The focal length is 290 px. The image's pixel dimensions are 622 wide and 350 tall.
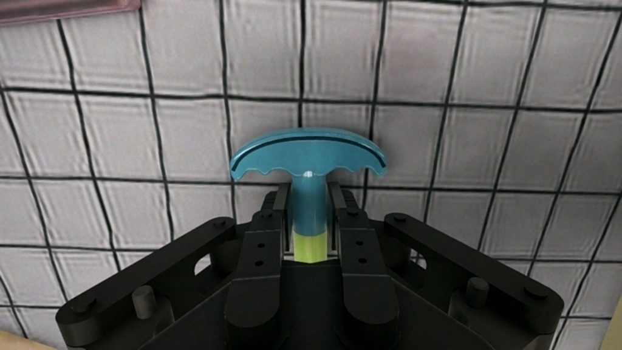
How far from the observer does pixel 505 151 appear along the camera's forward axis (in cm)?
16.2

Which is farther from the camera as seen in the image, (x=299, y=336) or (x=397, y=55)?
(x=397, y=55)

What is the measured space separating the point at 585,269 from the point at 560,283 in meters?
0.02

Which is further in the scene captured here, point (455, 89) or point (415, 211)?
point (415, 211)

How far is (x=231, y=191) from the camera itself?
16.7cm

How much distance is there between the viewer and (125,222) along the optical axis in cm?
17.3

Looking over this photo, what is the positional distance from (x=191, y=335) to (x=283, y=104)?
114 mm

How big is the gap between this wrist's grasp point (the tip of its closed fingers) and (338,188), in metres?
0.02

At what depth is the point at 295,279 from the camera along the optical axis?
0.274 ft

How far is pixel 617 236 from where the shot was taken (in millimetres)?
182

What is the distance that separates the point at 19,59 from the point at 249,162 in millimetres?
125

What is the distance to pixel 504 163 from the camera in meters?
0.16

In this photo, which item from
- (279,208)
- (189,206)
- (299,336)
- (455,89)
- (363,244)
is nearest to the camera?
(299,336)

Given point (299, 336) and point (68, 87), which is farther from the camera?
point (68, 87)

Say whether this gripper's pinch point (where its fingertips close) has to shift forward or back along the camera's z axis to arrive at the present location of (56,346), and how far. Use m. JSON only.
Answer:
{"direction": "forward", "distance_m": 0.048}

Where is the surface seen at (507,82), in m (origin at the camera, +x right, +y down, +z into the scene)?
(0.103, -0.048, 0.149)

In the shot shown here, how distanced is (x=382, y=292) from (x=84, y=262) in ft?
0.66

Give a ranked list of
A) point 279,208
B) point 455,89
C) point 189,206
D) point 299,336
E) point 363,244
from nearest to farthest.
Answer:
point 299,336
point 363,244
point 279,208
point 455,89
point 189,206

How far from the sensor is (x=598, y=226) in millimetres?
180

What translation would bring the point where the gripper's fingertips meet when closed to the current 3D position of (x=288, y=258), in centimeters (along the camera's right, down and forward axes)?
(-1.4, 3.8, 2.5)

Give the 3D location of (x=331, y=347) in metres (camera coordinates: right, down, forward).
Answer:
(0.005, 0.038, 0.062)

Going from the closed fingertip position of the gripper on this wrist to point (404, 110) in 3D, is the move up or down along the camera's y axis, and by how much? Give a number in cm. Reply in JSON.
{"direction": "up", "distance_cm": 5.0}

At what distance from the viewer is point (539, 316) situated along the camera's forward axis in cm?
7.0

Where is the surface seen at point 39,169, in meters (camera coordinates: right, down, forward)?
(-0.153, -0.003, 0.161)

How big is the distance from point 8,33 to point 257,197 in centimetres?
14.4

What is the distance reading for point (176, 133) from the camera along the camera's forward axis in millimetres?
155
